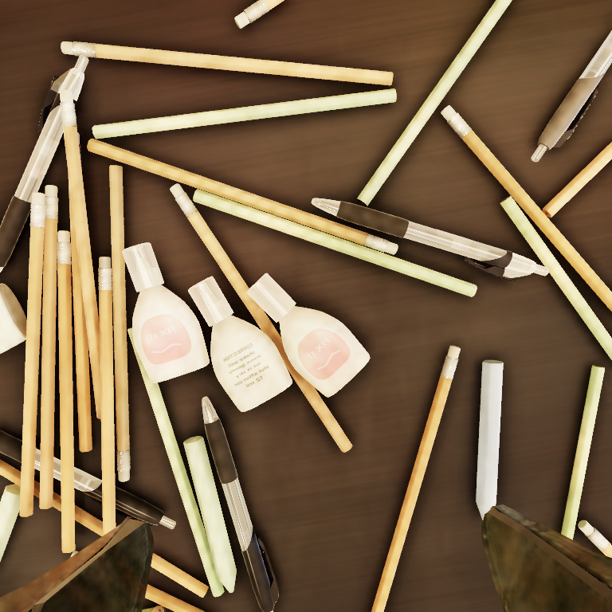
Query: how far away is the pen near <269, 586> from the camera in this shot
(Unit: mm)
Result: It's 325 mm away.
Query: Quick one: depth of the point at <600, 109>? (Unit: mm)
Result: Approximately 309 mm.
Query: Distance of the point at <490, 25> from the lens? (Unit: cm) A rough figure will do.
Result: I'd estimate 30 cm.
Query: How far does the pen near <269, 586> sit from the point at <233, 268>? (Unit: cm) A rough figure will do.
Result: Best guess: 20 cm.
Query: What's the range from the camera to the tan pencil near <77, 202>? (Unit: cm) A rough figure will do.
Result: 30 cm from the camera.
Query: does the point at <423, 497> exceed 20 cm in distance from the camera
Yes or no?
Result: yes
